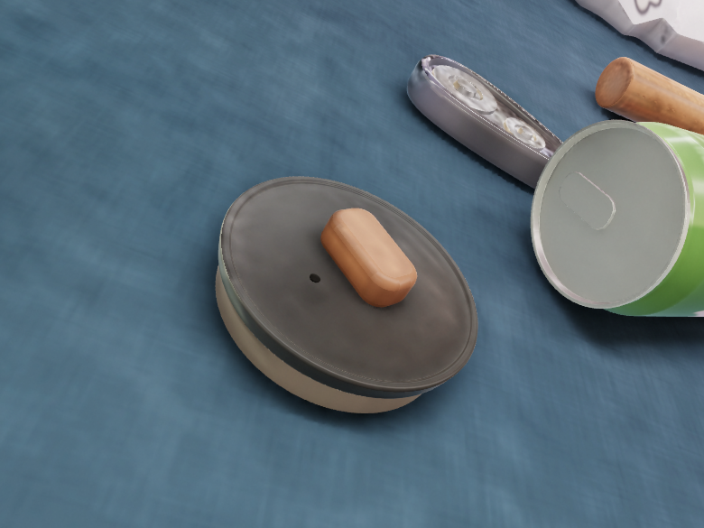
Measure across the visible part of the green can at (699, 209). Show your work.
Real size ≈ 5.1 cm
Edges: (698, 316), (700, 134)
Size in pixels = sqrt((700 - 698)^2 + (316 - 134)^2) = 182 px
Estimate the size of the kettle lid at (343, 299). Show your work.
Real size ≈ 5.5 cm
Edges: (219, 237), (467, 361)
Size in pixels = sqrt((467 - 219)^2 + (361 - 237)^2) = 277 px
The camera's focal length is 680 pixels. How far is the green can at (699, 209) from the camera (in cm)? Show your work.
Depth = focal length * real size / size in pixels = 680 * 5.1 / 182 = 19.1 cm
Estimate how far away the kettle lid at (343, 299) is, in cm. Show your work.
Depth = focal length * real size / size in pixels = 680 * 5.5 / 277 = 13.5 cm
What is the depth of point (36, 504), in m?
0.094
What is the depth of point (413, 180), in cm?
20.6
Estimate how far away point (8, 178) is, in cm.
13.2
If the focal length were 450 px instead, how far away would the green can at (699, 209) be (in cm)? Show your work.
Depth = focal length * real size / size in pixels = 450 * 5.1 / 182 = 12.6 cm
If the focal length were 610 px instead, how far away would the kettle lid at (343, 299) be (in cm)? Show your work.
Depth = focal length * real size / size in pixels = 610 * 5.5 / 277 = 12.1 cm
